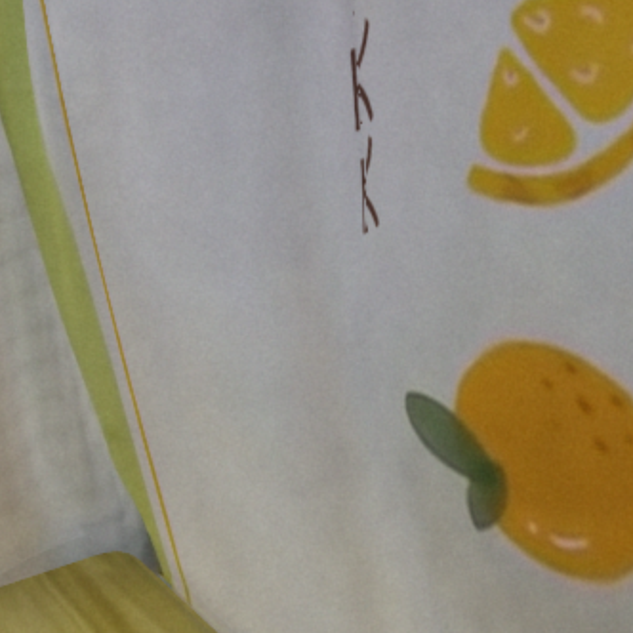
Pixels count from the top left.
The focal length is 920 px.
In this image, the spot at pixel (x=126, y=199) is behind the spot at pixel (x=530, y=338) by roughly 22.2 cm.
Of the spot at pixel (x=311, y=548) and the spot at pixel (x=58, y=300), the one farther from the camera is the spot at pixel (x=58, y=300).
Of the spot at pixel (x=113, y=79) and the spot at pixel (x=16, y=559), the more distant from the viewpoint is the spot at pixel (x=16, y=559).
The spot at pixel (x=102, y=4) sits 56.8 cm from the camera.
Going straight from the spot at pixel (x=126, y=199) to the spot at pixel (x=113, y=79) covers 7.8 cm.
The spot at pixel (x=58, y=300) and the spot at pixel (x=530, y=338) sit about 45.2 cm from each other.
